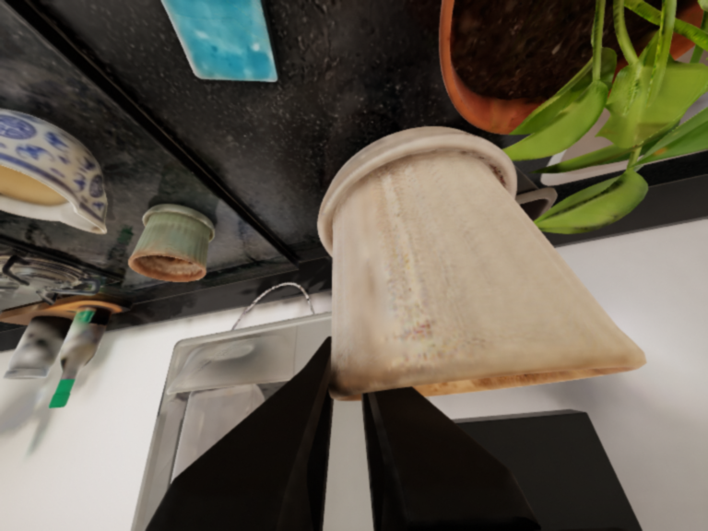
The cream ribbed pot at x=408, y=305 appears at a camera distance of 62 millimetres.
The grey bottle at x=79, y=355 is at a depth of 607 millimetres.
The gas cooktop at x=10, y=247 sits 423 millimetres from the camera.
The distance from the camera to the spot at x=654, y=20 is 139 millimetres.
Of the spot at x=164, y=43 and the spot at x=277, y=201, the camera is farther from the spot at x=277, y=201.
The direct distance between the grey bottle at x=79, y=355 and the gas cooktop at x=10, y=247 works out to 334 millimetres.
